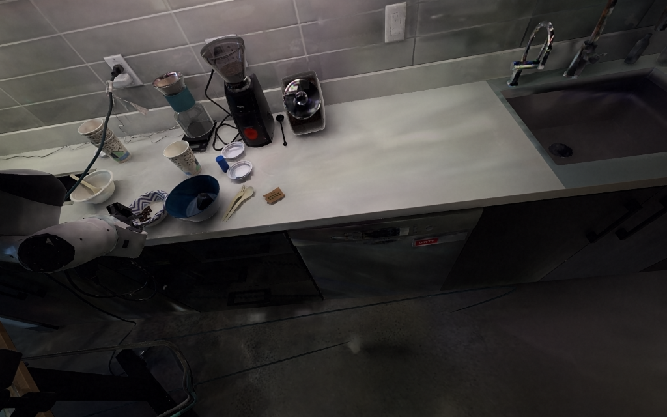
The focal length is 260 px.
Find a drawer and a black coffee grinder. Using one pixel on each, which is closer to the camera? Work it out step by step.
Drawer: at (281, 273), depth: about 112.4 cm
Black coffee grinder: at (241, 92), depth: about 89.1 cm
Comparison: 89.1 < 112.4
Answer: black coffee grinder
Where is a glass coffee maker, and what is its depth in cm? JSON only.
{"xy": [192, 113], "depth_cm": 103.1}
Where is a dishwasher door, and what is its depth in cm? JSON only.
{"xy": [406, 247], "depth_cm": 93.9}
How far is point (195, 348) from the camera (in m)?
1.46
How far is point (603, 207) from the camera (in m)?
0.83
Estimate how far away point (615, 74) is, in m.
1.00
